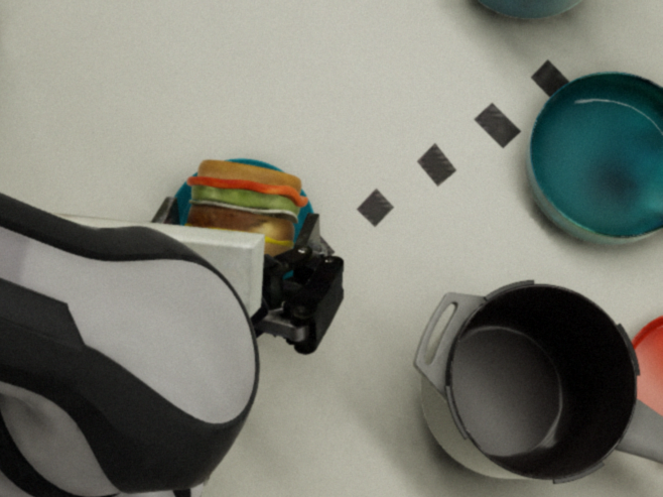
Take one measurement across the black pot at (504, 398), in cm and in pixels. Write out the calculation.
Real size ≈ 12.8 cm
Edges: (421, 401), (638, 366)
Size in pixels = √((638 − 421)² + (401 − 366)²) = 220 px
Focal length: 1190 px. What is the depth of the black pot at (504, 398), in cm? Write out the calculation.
Depth = focal length × real size ÷ size in pixels = 1190 × 12.8 ÷ 220 = 69.2 cm
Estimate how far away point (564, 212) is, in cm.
78.7
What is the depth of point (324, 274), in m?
0.67
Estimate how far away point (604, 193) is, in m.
0.79
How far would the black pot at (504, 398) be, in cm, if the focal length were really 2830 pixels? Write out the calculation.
Depth = focal length × real size ÷ size in pixels = 2830 × 12.8 ÷ 220 = 164.7 cm
